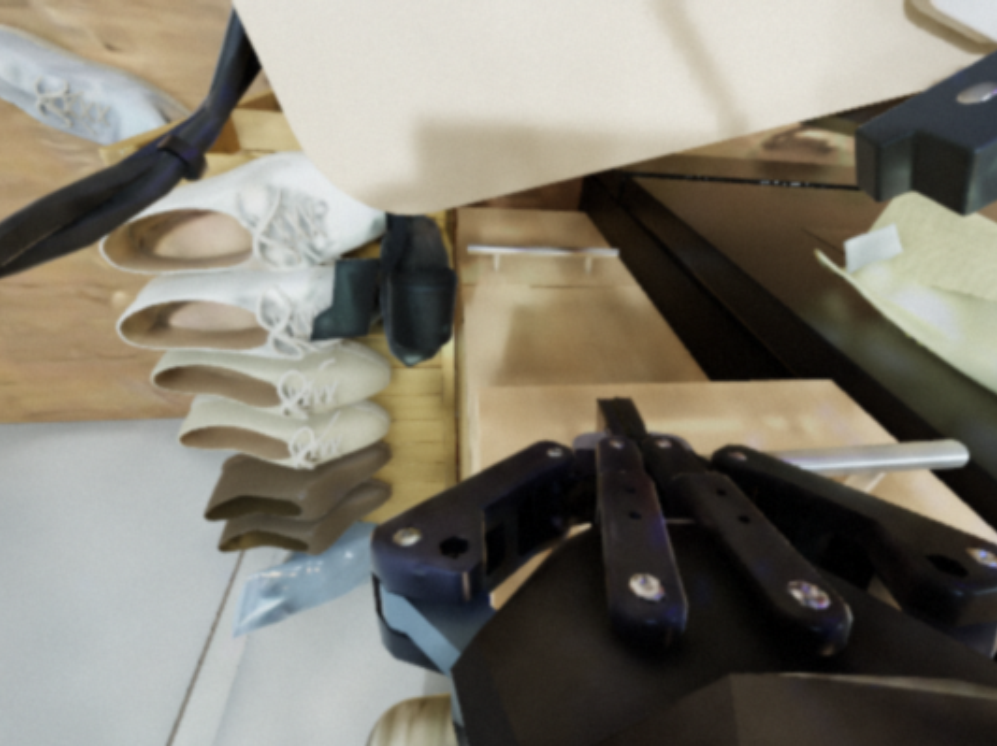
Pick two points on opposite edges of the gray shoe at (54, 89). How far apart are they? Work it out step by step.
True size: about 11.1 cm
Opposite edges: (41, 123), (69, 52)
Size in the image = sqrt((69 - 41)^2 + (123 - 52)^2) = 76 px
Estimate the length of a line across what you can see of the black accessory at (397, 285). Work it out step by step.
True size: about 10.5 cm
Opposite edges: (334, 269), (456, 301)
Size in the image = sqrt((456 - 334)^2 + (301 - 269)^2) = 126 px
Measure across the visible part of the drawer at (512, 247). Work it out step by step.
True size: about 23.5 cm
Opposite edges: (458, 248), (611, 247)
Size in the image = sqrt((611 - 458)^2 + (248 - 247)^2) = 153 px
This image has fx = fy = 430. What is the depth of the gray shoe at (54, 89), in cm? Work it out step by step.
Depth = focal length * true size / size in the image = 430 * 11.1 / 76 = 62.8 cm
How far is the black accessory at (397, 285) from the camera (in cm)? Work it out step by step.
Depth = focal length * true size / size in the image = 430 * 10.5 / 126 = 35.8 cm
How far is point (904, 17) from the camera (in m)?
0.114
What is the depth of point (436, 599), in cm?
7.8
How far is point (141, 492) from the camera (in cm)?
90.0
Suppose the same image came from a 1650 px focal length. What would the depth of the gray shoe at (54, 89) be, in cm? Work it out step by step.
Depth = focal length * true size / size in the image = 1650 * 11.1 / 76 = 241.0 cm
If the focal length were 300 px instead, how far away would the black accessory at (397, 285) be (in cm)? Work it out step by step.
Depth = focal length * true size / size in the image = 300 * 10.5 / 126 = 25.0 cm
